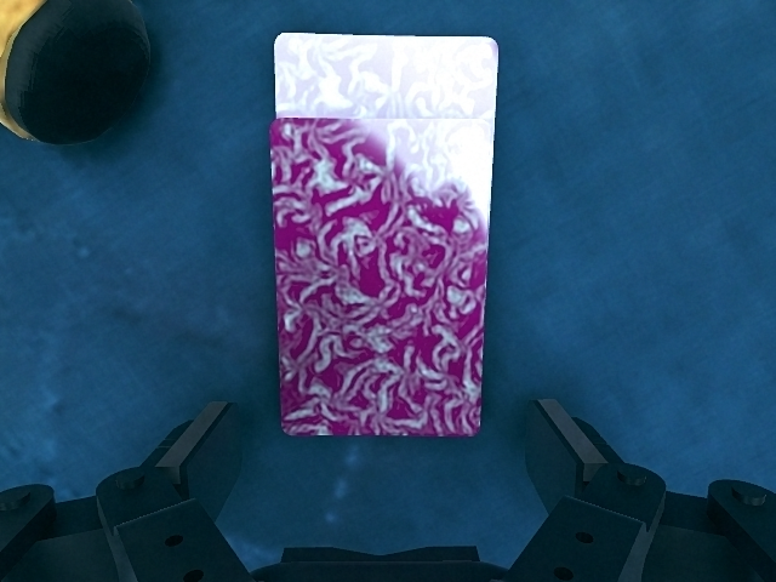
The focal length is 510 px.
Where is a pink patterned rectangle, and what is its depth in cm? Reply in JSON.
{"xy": [410, 366], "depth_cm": 14.5}
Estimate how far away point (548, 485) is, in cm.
12.5
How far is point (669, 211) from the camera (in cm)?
14.1
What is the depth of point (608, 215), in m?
0.141
